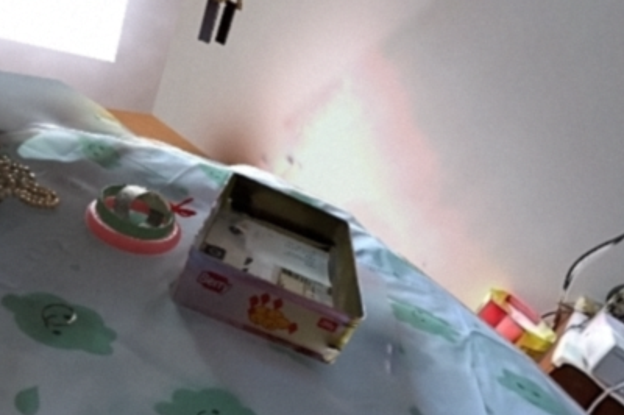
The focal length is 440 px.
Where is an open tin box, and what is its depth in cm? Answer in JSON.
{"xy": [242, 303], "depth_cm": 34.3}
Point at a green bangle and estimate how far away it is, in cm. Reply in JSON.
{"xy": [122, 225], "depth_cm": 36.3}
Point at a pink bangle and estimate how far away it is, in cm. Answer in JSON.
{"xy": [150, 247], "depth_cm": 37.0}
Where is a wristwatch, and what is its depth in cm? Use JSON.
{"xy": [156, 214], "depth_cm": 41.6}
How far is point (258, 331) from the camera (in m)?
0.35
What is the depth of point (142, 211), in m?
0.43
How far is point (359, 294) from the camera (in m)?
0.37
